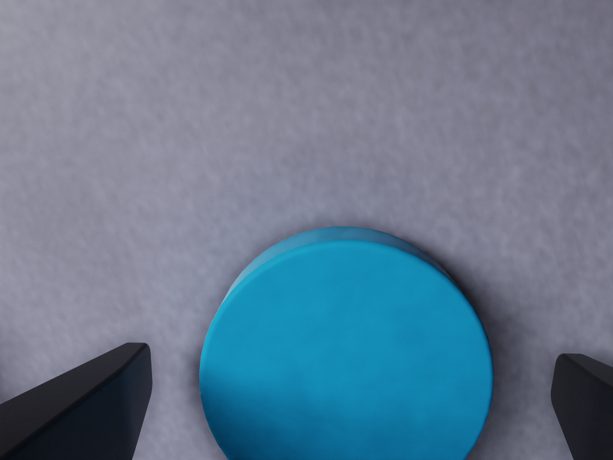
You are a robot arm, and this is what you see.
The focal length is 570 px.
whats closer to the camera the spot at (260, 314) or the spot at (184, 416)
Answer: spot at (260, 314)
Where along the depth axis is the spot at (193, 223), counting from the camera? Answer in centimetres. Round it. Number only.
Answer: 11
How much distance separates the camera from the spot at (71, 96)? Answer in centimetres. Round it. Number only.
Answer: 11
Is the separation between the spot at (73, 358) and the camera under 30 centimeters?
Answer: yes
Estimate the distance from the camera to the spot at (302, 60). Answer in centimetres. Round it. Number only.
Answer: 11
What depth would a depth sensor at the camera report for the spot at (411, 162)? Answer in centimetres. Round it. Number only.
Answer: 11
